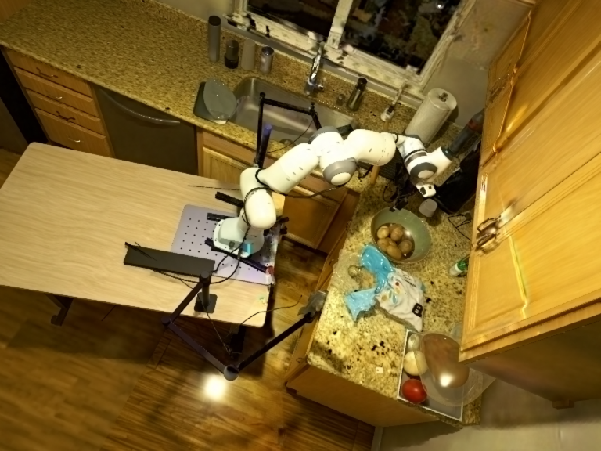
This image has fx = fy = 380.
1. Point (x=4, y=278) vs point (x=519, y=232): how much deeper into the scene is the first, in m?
0.42 m
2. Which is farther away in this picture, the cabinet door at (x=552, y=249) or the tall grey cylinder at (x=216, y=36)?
The tall grey cylinder
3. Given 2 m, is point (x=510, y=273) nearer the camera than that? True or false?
True
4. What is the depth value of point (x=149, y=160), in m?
2.44 m
